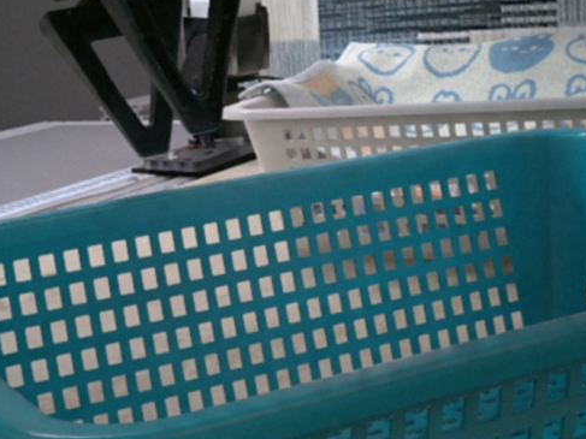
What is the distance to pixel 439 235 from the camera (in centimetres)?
56.5

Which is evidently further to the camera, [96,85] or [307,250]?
[307,250]

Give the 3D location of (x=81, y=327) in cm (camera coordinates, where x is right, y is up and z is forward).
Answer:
(-12.5, -6.4, 70.1)

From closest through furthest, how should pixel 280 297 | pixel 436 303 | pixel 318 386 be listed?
pixel 318 386, pixel 280 297, pixel 436 303

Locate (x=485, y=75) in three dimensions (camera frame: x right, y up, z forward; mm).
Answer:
(150, 113, 942)

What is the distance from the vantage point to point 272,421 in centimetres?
25.3

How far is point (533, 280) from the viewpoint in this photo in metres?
0.586

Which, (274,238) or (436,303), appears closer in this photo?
(274,238)

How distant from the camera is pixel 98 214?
0.491m

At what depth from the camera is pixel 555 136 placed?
1.930 feet

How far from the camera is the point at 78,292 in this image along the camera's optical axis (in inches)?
30.74

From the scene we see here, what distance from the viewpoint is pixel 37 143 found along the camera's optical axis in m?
1.556

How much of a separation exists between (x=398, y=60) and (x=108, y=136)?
665 mm

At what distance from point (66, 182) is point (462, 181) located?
72.6 cm

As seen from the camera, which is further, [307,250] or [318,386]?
[307,250]

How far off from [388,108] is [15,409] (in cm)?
49.6

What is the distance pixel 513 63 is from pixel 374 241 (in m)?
0.433

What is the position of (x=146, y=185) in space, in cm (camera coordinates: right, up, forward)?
(-14.6, 3.3, 118.2)

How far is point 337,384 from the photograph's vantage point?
0.263 m

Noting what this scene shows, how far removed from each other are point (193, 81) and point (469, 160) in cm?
69.8

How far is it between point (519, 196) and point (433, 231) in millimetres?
52

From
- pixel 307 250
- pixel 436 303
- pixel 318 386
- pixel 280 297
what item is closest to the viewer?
pixel 318 386

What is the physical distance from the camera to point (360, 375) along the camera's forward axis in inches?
10.54
